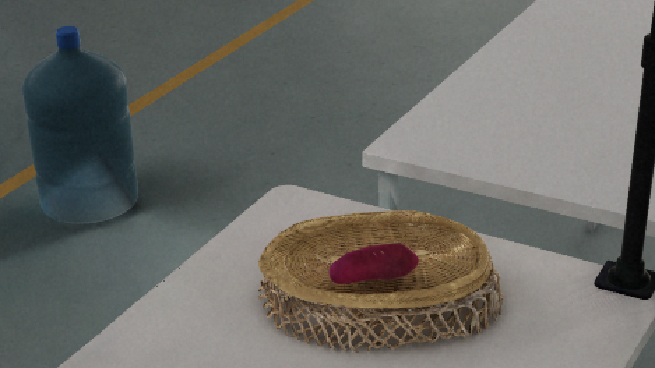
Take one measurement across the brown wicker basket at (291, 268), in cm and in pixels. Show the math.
Actual size ≈ 30.5 cm
Opposite edges: (258, 290), (497, 271)
Apparent size = √((497 − 258)² + (290 − 271)²) = 240 px
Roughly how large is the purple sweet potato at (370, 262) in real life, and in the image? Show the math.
Actual size ≈ 11.0 cm
Opposite edges: (329, 267), (418, 258)
Apparent size = √((418 − 329)² + (267 − 258)²) = 89 px
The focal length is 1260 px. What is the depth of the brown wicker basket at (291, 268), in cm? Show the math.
Depth = focal length × actual size ÷ apparent size = 1260 × 30.5 ÷ 240 = 160.1 cm
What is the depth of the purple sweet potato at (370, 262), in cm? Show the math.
Depth = focal length × actual size ÷ apparent size = 1260 × 11.0 ÷ 89 = 155.7 cm
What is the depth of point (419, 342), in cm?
154.2
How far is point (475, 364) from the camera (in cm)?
151.1
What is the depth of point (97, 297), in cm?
302.8
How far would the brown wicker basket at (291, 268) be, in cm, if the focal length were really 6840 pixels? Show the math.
Depth = focal length × actual size ÷ apparent size = 6840 × 30.5 ÷ 240 = 869.2 cm
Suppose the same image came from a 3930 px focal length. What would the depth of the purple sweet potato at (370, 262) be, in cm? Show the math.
Depth = focal length × actual size ÷ apparent size = 3930 × 11.0 ÷ 89 = 485.7 cm
